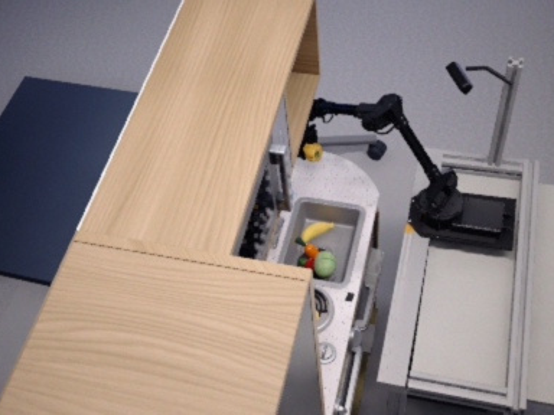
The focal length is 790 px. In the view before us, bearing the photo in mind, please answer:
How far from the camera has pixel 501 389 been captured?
1.728m

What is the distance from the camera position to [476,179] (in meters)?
2.115

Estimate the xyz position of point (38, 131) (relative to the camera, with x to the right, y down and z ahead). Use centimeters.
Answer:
(-93.8, -29.8, 305.7)

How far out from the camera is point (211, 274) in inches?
47.04

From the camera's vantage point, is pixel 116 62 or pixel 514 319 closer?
pixel 514 319

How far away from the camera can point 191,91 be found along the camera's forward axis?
56.17 inches

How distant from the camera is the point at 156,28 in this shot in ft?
11.206

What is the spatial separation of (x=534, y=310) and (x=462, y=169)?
17.26 inches

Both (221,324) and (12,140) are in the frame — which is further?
(12,140)

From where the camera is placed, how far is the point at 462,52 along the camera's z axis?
3.165m

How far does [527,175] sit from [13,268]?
5.588 ft

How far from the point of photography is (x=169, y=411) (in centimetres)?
107.2

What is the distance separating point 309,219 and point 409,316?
1.434 feet

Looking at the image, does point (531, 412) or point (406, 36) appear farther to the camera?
point (406, 36)

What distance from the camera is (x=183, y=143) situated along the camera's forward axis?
4.445ft

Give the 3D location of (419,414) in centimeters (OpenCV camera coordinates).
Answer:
(37.7, 55.1, 210.9)

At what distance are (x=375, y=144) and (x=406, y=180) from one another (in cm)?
16.9
